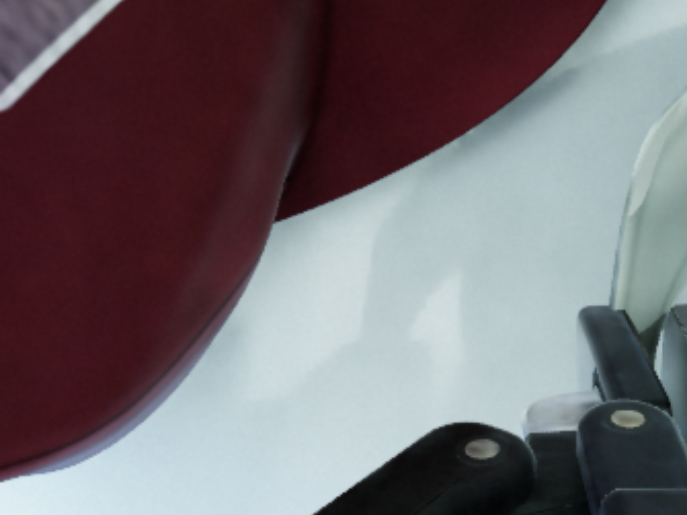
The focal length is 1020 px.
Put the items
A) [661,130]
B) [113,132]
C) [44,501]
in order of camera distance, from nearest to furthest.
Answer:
[661,130] < [113,132] < [44,501]

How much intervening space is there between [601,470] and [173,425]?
0.612ft

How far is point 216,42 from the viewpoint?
17.4cm

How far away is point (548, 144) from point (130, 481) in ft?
0.503

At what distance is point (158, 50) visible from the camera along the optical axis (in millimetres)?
168

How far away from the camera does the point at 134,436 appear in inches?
11.13

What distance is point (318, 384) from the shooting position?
0.267m

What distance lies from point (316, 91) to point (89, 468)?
0.453 ft

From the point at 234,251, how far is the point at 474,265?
0.068 m

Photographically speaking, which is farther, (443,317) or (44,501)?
(44,501)

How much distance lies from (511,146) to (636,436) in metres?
0.120

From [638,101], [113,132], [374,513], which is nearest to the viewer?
[374,513]

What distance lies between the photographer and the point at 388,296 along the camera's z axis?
0.823 ft

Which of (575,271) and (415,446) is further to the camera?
(575,271)

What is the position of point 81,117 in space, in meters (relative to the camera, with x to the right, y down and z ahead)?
(-0.042, -0.022, 0.167)

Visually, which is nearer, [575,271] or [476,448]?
[476,448]

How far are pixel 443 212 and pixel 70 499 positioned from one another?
144 millimetres

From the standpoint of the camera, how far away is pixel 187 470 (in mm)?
287

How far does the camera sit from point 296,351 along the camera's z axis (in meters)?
0.262

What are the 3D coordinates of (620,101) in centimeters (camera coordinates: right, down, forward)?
(6.0, -3.4, 21.9)

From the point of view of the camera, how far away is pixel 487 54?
208 millimetres

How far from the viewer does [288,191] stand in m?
0.234

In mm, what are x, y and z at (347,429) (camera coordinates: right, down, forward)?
(1, 46, 273)
